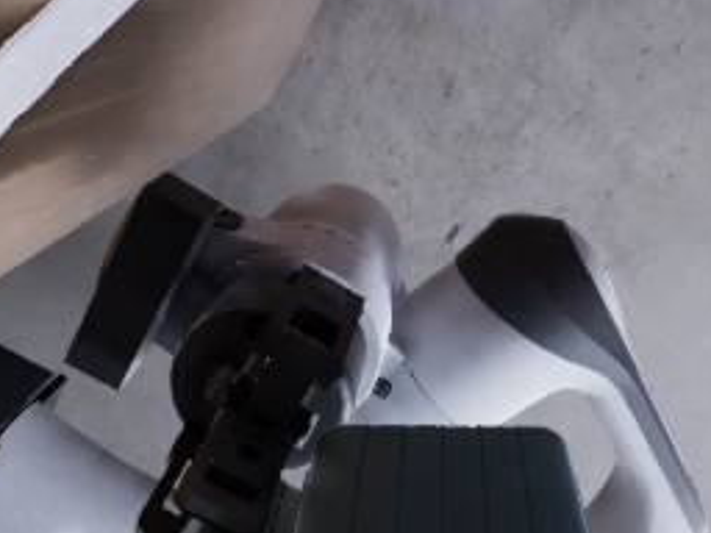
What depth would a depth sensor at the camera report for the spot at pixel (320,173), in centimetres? 112.4
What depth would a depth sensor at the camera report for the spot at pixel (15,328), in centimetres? 128.4
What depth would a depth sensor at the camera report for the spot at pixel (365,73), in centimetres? 106.9
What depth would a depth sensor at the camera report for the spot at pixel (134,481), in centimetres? 73.1
